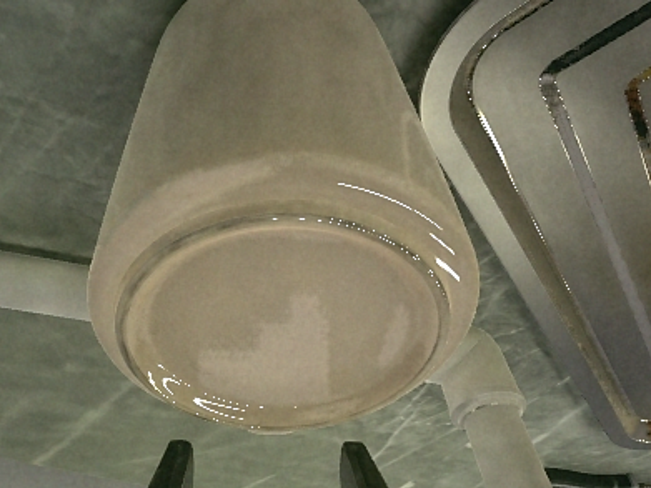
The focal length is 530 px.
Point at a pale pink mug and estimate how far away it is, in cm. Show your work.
Pixel: (230, 202)
Edges: (103, 217), (461, 217)
Size in the image = 461 - 103 = 358 px
Physical size ≈ 6.7 cm
Distance from the camera = focal length * physical size / size in the image = 530 * 6.7 / 358 = 9.9 cm
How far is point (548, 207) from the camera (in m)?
0.230
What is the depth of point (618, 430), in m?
0.341
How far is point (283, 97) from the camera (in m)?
0.103
